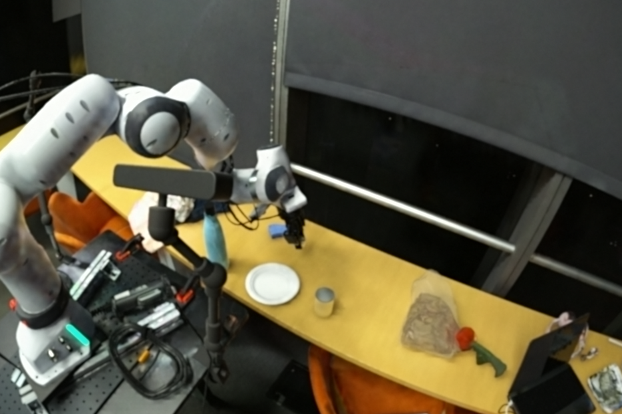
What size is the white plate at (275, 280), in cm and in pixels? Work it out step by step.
Physical size: about 17.2 cm
Edges: (246, 283), (299, 283)
Size in the image = 299 - 246 = 53 px
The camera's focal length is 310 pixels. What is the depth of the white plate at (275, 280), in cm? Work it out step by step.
Depth = focal length * physical size / size in the image = 310 * 17.2 / 53 = 100.6 cm
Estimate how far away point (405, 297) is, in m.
1.004
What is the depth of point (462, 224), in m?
1.076
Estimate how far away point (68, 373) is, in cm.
39.7
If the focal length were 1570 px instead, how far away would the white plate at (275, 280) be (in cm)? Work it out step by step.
Depth = focal length * physical size / size in the image = 1570 * 17.2 / 53 = 509.5 cm
